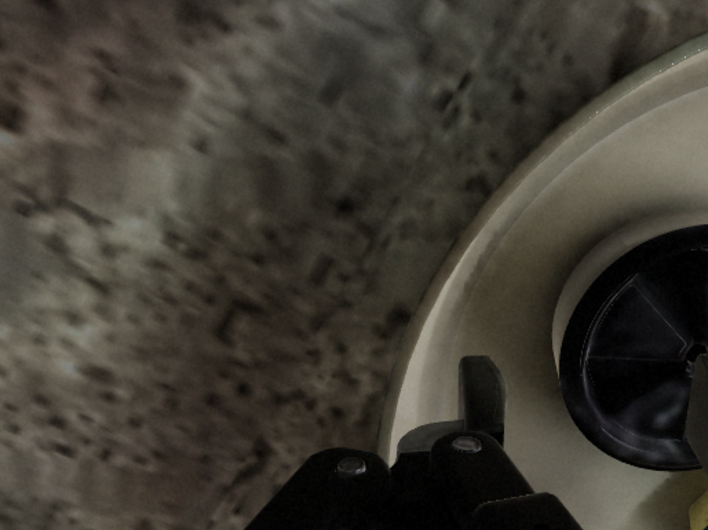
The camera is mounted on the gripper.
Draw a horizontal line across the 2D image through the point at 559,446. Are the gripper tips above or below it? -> Above.
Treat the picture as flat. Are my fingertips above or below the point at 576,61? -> Below.
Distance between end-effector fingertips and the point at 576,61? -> About 0.117 m.
